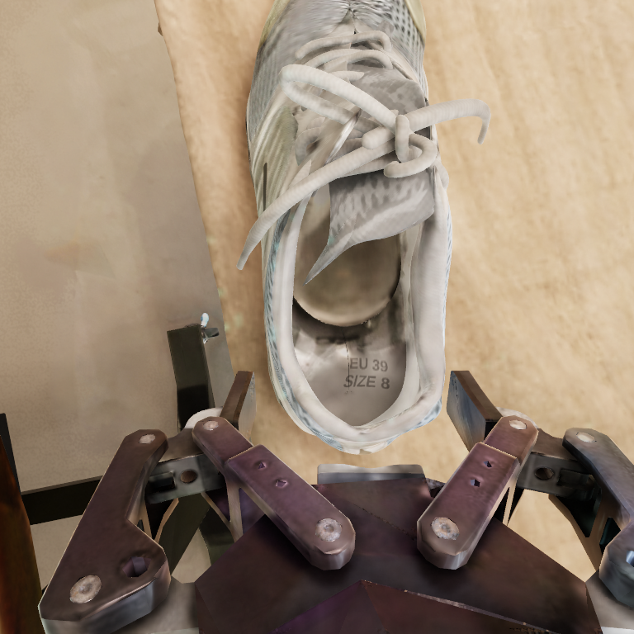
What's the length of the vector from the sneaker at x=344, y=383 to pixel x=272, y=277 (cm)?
Straight line: 8.5 cm.
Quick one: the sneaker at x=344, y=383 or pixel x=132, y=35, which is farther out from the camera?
I'd go with pixel x=132, y=35.
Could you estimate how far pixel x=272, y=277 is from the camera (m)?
Looks like 0.162 m.
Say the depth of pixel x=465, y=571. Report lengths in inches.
About 3.4 in from the camera.
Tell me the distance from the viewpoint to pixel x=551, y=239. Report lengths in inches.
Pixel x=551, y=239 sits about 9.6 in away.
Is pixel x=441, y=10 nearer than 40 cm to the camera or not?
Yes
